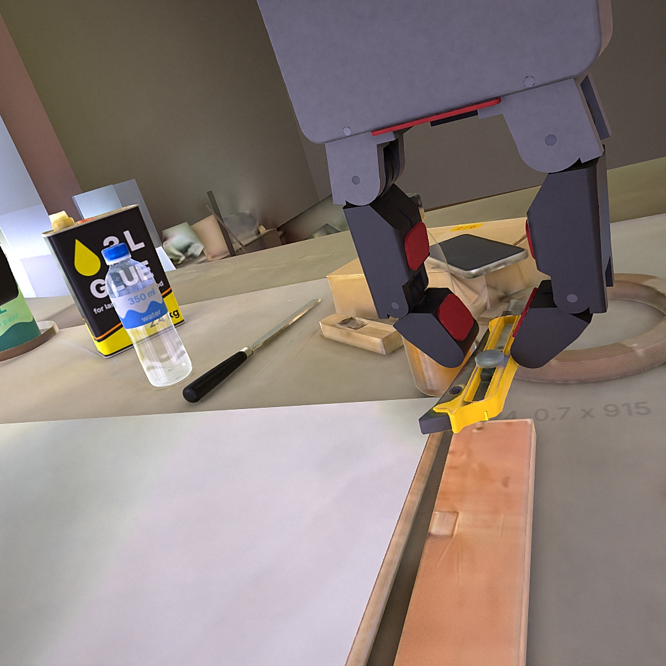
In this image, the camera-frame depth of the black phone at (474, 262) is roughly 0.620 meters.
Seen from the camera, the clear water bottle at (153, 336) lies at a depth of 0.743 meters.
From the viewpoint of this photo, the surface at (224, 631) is 0.310 meters away.
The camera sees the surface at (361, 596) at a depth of 0.304 meters.
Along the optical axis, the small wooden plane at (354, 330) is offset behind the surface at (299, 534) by 0.328 meters.
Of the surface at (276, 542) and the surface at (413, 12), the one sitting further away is the surface at (276, 542).
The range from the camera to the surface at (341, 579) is 0.320 meters.
